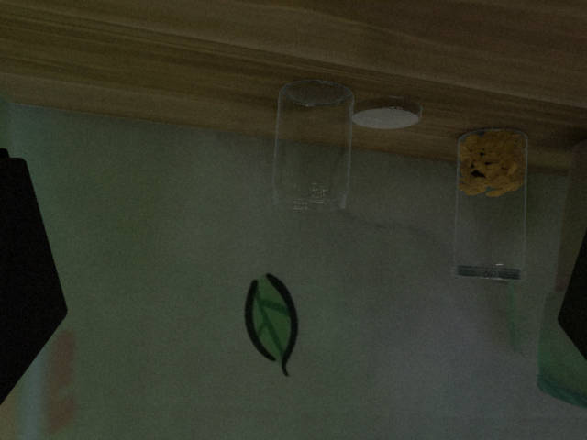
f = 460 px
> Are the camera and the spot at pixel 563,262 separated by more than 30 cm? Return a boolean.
true
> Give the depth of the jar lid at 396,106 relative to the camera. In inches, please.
16.4 in
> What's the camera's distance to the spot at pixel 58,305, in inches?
2.8 in
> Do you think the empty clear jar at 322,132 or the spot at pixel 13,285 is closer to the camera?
the spot at pixel 13,285
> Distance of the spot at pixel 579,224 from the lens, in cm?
48.7 cm
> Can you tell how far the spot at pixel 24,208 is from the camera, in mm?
62 mm
